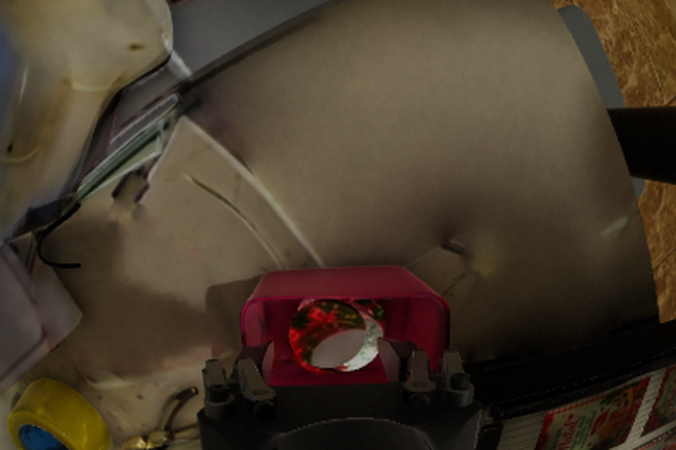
Q: Of the red card at pixel (567, 423) and point (510, 260), which do my fingertips lie closer to?
A: point (510, 260)
Q: Exercise: find the lateral displacement from the fingertips to the yellow tape roll at pixel (62, 421). I need it in inches.
A: 9.0 in to the left
Q: How close are the fingertips to the round disc at pixel (320, 327), distance-wise, in inches?
A: 1.1 in
Q: Estimate the straight-line distance from the gripper tips to point (334, 266). I need it in inches.
A: 2.6 in
Q: need to line up on point (485, 435), how much each way
I need it in inches.
A: 5.4 in to the right and 4.0 in down
Q: please estimate depth for the yellow tape roll at pixel (62, 421)
I need it in inches.
A: 10.6 in
Q: Forward gap along the approach axis between gripper tips and point (485, 435), in inches?
A: 1.5 in
